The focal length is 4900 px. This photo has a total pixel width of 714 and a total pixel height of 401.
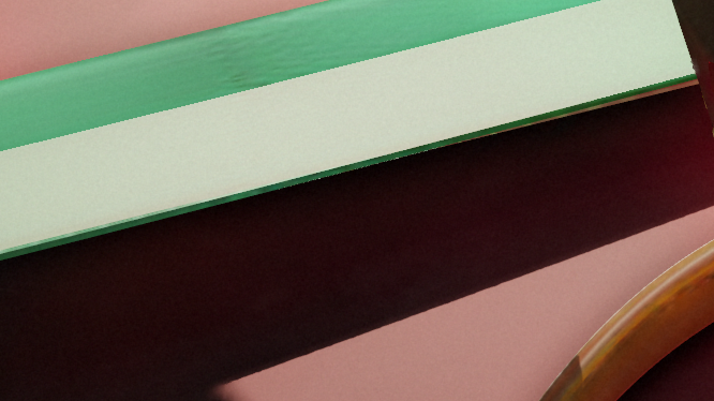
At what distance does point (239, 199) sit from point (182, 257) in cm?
1.0

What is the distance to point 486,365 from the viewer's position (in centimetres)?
56.4

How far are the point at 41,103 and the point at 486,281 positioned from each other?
0.057 meters

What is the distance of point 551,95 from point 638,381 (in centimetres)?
3.8

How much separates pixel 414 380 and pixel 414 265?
0.052 ft

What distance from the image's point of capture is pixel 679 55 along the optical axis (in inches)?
22.94

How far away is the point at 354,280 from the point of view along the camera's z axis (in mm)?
571

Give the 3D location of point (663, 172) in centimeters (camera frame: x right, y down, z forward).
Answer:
(3.6, -0.3, 57.8)

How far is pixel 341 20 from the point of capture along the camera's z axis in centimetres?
58.5

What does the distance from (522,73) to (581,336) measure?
0.035m

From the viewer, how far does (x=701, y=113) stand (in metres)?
0.583

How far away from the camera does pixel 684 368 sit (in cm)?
56.3

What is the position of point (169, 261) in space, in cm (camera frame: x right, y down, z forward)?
(-2.2, 0.7, 57.4)

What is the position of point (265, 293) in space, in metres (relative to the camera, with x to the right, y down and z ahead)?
(-0.011, 0.011, 0.570)

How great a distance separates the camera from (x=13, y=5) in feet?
1.955

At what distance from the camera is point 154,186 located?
22.42 inches

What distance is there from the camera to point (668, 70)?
0.581 metres
